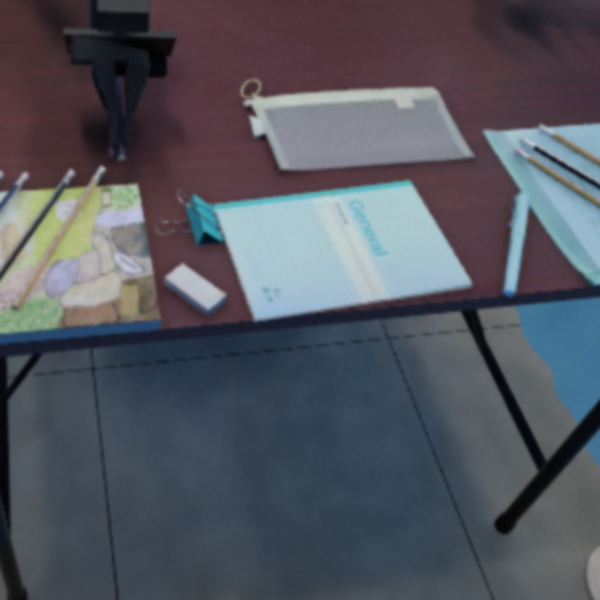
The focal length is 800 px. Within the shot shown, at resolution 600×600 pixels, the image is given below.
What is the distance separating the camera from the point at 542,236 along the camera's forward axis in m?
0.817

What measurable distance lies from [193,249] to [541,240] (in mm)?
344

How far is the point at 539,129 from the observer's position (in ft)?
3.024

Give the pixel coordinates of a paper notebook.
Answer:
(394, 234)

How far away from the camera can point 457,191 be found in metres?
0.840

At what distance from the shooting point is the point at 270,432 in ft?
4.832

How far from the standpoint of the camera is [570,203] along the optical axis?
0.852m

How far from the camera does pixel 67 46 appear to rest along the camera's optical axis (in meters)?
0.725

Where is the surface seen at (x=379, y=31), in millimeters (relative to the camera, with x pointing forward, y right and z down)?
(1015, 96, -340)

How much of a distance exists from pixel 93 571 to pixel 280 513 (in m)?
0.326

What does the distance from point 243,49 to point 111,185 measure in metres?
0.301

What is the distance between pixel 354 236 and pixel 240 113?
211 millimetres

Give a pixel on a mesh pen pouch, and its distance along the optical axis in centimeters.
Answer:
(359, 125), 87.6 centimeters

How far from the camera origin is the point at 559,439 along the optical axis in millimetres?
1579

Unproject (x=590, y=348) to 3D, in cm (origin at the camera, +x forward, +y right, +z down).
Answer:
(131.9, 44.7, 7.5)

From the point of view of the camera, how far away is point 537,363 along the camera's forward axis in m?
1.689
